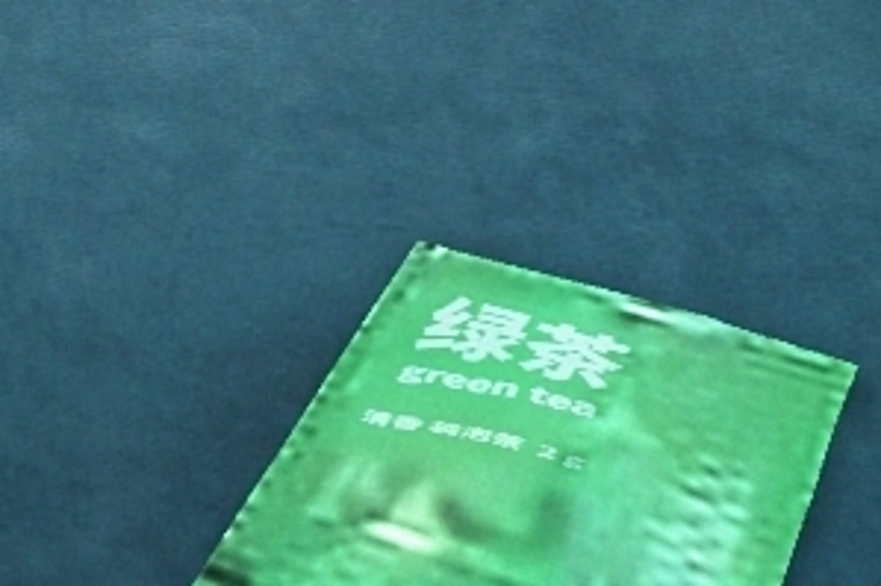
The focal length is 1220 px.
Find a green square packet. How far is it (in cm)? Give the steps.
Location: (428, 460)
Opposite edges: (308, 406), (786, 570)
Size in the image = sqrt((786 - 308)^2 + (570 - 406)^2) = 505 px
Actual size: about 8.4 cm
Distance = focal length * actual size / size in the image = 1220 * 8.4 / 505 = 20.3 cm
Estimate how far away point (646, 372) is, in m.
0.221
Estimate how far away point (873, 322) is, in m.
0.236
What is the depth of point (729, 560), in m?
0.194
